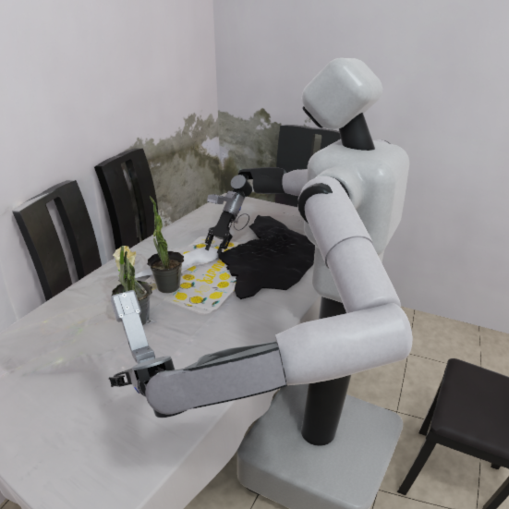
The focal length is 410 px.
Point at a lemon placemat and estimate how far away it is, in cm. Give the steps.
Location: (197, 290)
Endpoints: (165, 297), (235, 278)
Span in the image = √((235 - 165)² + (297 - 278)²) = 73 px
Actual span ≈ 24.5 cm
Depth = focal length · actual span / span in the image = 410 · 24.5 / 73 = 137.6 cm
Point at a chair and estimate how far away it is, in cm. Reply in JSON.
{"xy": [64, 193], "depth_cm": 137.6}
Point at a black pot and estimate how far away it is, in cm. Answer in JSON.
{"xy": [164, 284], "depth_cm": 129.5}
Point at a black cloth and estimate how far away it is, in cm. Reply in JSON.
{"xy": [261, 260], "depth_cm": 143.5}
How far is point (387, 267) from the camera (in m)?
2.39
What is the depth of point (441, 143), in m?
1.85
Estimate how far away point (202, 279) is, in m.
1.38
